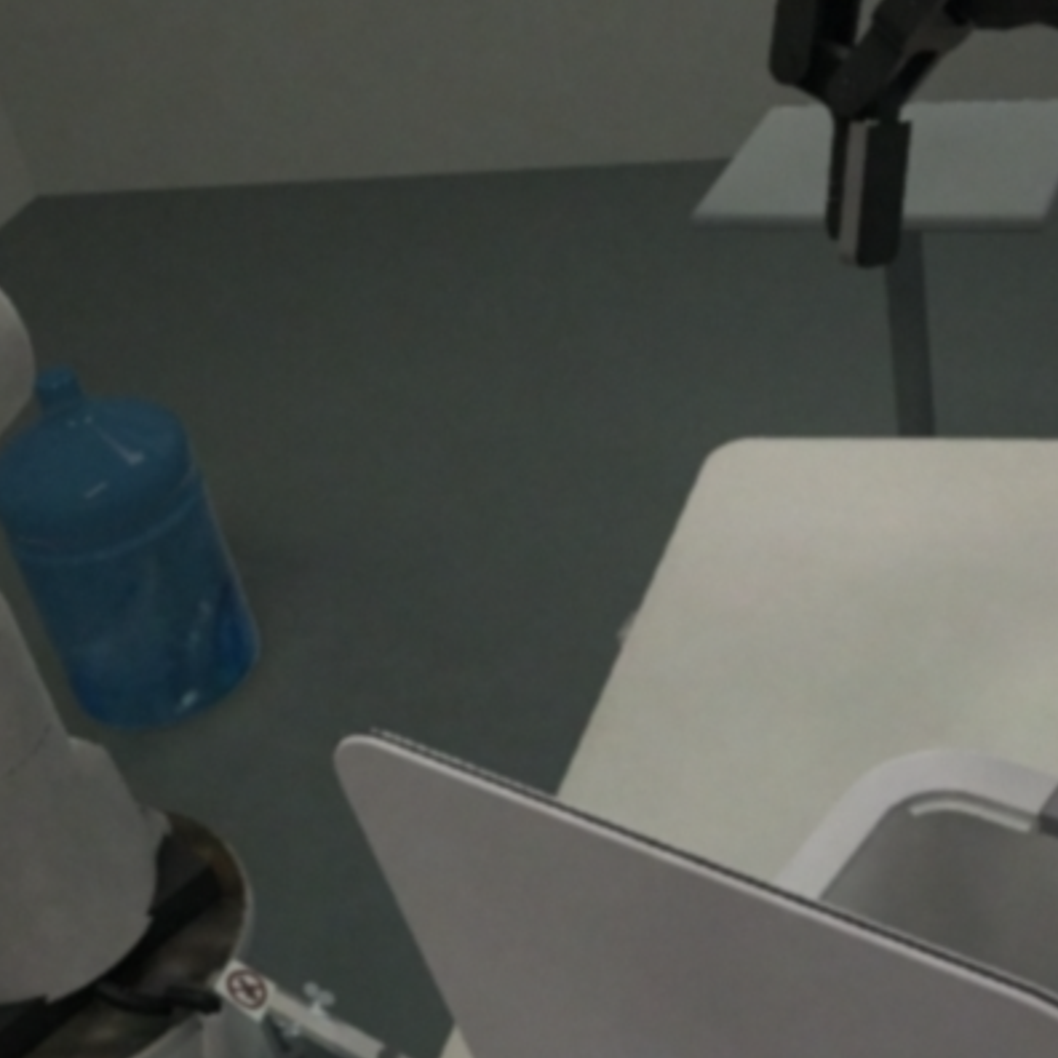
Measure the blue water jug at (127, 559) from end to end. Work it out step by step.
Physical size ≈ 50.6 cm
Edges: (45, 371), (196, 715)
Size in the image = √((196 − 45)² + (715 − 371)²) = 376 px
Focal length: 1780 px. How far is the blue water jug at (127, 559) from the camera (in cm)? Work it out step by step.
Depth = focal length × physical size ÷ size in the image = 1780 × 50.6 ÷ 376 = 239.5 cm
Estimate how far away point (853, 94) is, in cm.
45.6
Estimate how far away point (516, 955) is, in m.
0.329
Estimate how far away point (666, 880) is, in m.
0.274
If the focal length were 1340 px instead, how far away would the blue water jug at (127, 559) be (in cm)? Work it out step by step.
Depth = focal length × physical size ÷ size in the image = 1340 × 50.6 ÷ 376 = 180.3 cm
